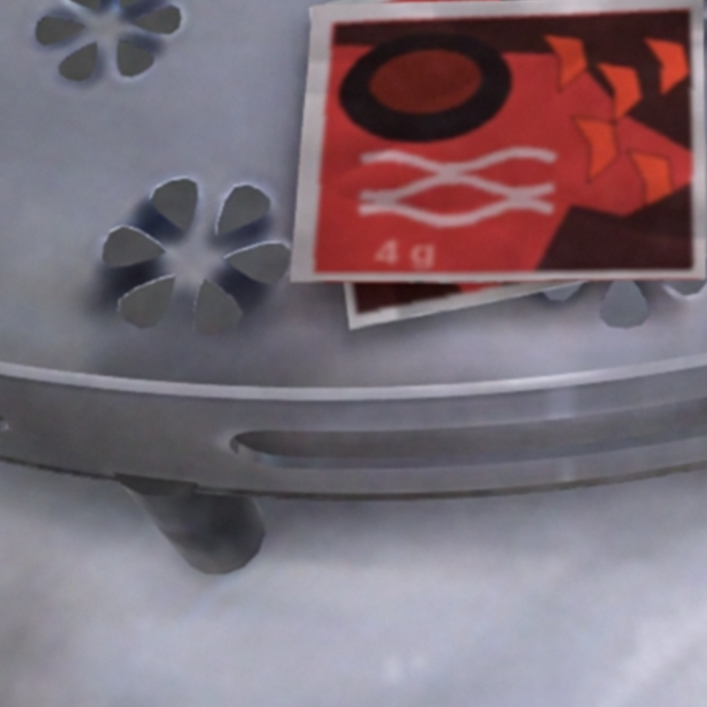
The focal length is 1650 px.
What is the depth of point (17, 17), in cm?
26.6
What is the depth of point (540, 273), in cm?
23.2
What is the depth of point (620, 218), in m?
0.235
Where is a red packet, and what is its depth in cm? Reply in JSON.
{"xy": [462, 197], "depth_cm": 23.7}
